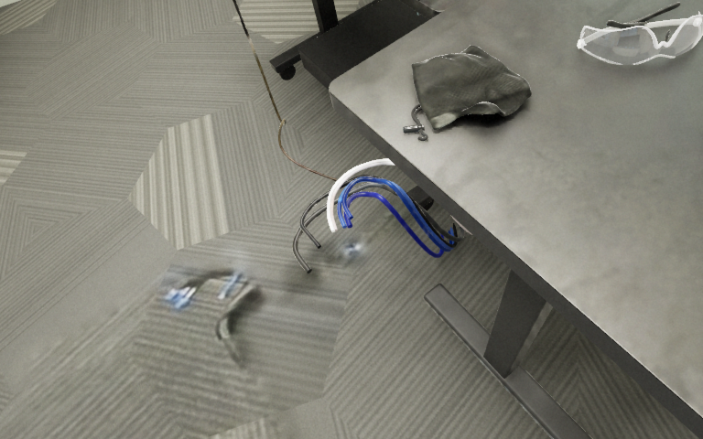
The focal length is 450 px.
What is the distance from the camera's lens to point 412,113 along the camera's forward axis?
1.747 feet

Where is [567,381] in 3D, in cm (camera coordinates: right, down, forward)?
(52.9, 39.9, 111.6)

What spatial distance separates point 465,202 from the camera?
462mm

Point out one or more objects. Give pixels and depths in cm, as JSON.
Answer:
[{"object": "clear safety glasses", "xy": [599, 42], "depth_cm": 52.2}]

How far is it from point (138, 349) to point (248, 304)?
35.4cm

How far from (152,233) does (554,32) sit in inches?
56.41

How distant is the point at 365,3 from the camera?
211.8cm

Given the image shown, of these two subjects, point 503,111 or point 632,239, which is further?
point 503,111

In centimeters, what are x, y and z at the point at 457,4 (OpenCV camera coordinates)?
(14.8, -30.2, 63.6)

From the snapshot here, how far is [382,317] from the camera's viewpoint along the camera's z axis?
128.7 centimetres

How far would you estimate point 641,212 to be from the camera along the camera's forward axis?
16.78 inches

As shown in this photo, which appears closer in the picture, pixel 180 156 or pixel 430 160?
pixel 430 160

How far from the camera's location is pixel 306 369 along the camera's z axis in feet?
4.088

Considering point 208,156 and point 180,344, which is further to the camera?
point 208,156

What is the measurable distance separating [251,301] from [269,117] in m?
0.785

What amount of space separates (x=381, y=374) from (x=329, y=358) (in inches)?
5.83

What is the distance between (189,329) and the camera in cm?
137.5

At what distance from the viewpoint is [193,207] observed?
1.633 meters
